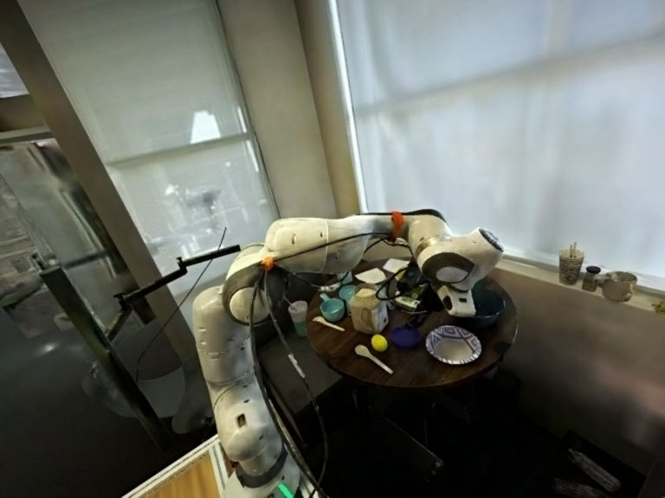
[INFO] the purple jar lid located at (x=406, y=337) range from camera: 918 millimeters
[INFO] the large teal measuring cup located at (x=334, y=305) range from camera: 1115 millimeters
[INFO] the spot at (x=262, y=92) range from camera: 2017 millimeters
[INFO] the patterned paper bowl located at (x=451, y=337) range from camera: 874 millimeters
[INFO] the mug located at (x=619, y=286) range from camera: 1095 millimeters
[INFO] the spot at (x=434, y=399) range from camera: 1169 millimeters
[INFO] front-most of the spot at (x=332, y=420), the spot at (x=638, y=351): the spot at (x=638, y=351)
